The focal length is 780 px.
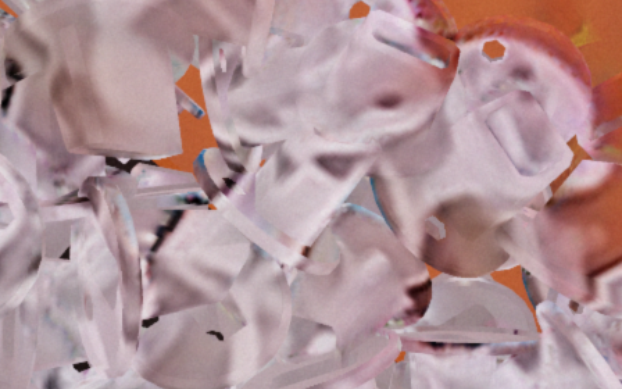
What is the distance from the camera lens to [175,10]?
0.13 meters

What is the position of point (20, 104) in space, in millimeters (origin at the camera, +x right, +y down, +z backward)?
(-49, -15, -130)

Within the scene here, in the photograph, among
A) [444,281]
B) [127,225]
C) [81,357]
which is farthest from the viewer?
[444,281]

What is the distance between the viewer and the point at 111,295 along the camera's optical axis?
0.424 ft

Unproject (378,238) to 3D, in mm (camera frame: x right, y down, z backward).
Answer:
(13, 8, -152)

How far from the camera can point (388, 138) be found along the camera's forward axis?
143 mm

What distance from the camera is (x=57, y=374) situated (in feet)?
0.49

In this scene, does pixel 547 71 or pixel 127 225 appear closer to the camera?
pixel 127 225

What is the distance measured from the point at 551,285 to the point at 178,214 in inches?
2.69

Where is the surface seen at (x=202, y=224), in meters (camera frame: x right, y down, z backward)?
(-0.019, 0.005, -0.137)

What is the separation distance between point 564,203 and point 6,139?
0.10 metres

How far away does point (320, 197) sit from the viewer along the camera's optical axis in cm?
13.7

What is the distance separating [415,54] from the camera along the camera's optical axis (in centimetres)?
13.7

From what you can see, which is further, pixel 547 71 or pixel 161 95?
pixel 547 71

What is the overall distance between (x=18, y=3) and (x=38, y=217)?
0.05 metres

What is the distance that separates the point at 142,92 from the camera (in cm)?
12.7

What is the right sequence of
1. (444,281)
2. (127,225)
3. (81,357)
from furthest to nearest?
(444,281) → (81,357) → (127,225)

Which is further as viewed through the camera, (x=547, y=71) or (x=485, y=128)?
(x=547, y=71)

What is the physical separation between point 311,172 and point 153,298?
0.113ft

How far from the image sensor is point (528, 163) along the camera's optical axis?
143mm

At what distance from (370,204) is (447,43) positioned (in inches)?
3.31

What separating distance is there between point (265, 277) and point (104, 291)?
0.106 feet

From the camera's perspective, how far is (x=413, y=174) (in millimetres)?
143
